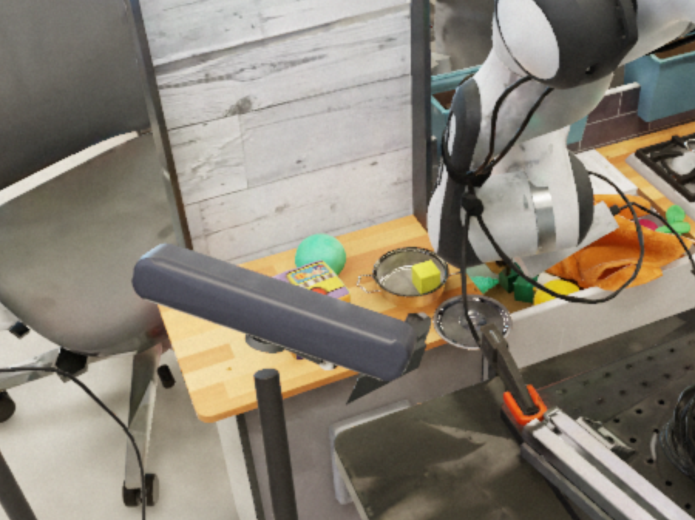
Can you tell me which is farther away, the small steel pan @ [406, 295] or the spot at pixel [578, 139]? The spot at pixel [578, 139]
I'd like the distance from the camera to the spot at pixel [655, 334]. 91.3 centimeters
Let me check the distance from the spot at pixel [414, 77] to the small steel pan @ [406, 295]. 28.4 centimeters
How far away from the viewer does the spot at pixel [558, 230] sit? 95.3 centimeters
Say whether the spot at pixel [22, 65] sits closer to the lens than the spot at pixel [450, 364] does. No
